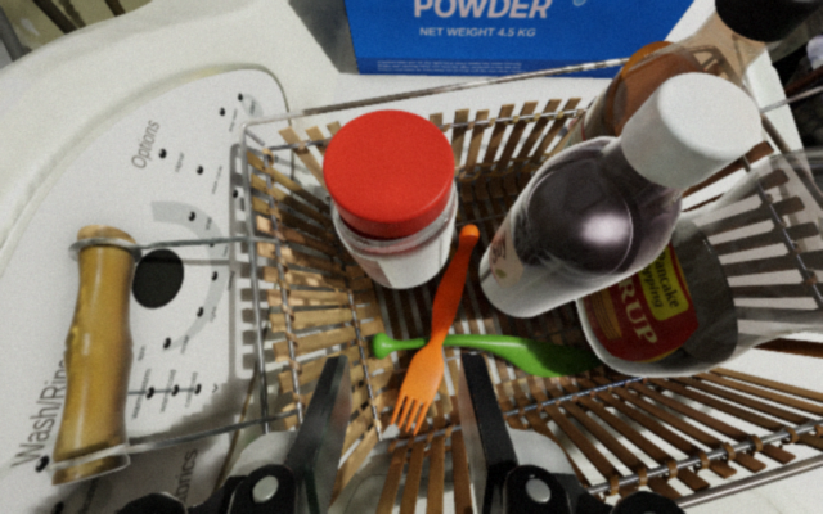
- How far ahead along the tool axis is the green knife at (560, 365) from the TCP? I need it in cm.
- 11.2 centimeters forward.
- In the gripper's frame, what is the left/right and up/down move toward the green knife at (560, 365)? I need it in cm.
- The in-plane displacement from the gripper axis to the green knife at (560, 365) amounts to 11.3 centimeters to the right and 8.7 centimeters down.
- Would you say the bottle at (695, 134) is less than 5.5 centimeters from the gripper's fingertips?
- no
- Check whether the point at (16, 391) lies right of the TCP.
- no
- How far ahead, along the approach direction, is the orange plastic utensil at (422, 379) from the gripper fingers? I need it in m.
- Approx. 0.095 meters.
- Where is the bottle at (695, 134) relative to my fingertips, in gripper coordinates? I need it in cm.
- Using the gripper's own axes, the move from the fingertips to the bottle at (695, 134) is 7.8 centimeters to the right, 7.6 centimeters up and 0.7 centimeters forward.
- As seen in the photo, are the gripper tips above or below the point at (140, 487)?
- The gripper tips appear above the point at (140, 487) in the photo.
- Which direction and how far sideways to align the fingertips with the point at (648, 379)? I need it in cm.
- For the point at (648, 379): 16.9 centimeters to the right.
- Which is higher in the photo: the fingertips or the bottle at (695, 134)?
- In the photo, the bottle at (695, 134) appears higher than the fingertips.
